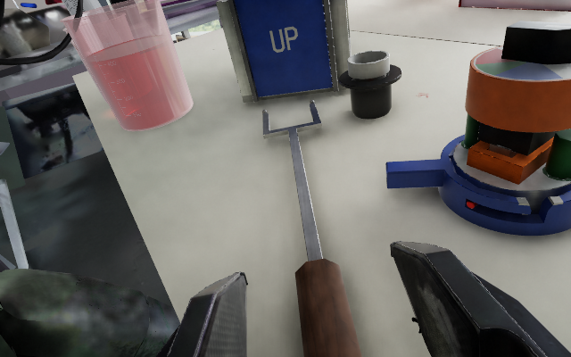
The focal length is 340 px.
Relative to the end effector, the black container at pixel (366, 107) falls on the right.
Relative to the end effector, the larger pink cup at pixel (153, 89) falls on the left.
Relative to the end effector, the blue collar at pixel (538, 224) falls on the right.
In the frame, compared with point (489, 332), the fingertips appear higher.
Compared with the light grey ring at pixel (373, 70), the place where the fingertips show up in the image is lower.
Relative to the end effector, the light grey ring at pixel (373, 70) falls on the right.
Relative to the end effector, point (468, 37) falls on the right.
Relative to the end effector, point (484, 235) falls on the right.
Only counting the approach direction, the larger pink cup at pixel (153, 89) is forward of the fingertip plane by 25.2 centimetres.
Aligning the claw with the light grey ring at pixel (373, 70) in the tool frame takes 6.1 centimetres right and 6.5 centimetres up.
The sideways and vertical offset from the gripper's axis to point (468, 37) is 21.5 centimetres right and 10.3 centimetres up.
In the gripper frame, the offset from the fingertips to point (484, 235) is 8.9 centimetres right, 1.3 centimetres down and 5.0 centimetres forward.
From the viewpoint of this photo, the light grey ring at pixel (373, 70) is 26.0 centimetres away.
